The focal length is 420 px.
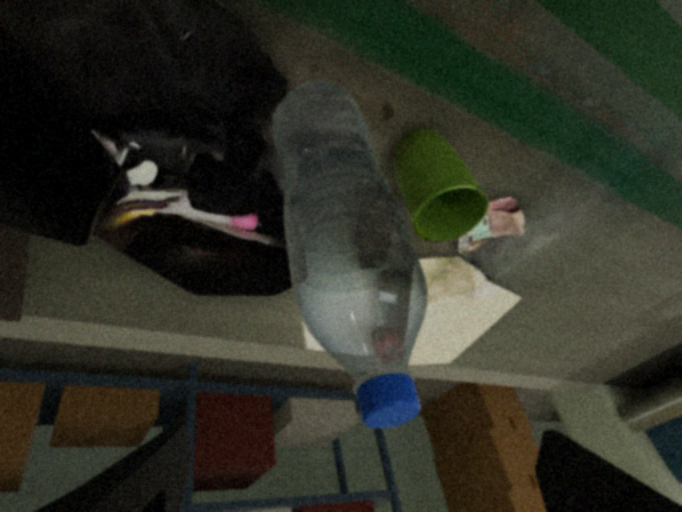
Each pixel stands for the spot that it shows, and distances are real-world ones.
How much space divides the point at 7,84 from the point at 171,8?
0.123m

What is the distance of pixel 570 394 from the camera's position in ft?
4.123

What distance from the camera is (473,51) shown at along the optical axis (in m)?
0.383

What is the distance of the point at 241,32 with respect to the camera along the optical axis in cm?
32.8

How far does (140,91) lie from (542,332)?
0.827 metres

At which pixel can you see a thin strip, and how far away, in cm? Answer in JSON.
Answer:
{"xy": [241, 234], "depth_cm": 48.1}

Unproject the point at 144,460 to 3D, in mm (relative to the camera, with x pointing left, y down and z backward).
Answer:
(40, 42, -87)

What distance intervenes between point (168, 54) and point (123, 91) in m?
0.045

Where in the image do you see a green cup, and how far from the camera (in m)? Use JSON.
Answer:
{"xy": [446, 182], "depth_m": 0.369}

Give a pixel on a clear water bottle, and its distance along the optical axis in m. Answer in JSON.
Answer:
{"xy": [350, 275], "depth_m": 0.229}

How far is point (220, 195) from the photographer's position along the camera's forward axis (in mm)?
435

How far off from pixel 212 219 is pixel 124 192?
8.9 centimetres

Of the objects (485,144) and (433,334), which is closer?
(485,144)

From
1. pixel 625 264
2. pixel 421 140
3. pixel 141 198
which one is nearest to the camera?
pixel 141 198

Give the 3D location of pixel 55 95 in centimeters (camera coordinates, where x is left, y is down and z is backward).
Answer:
(21.0, -11.8, -31.2)

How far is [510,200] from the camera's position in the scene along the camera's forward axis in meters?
0.537

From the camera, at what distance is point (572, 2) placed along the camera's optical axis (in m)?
0.365

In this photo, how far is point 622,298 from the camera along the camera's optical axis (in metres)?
0.811

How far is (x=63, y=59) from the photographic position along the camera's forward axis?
0.297 m

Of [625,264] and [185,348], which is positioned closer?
[185,348]
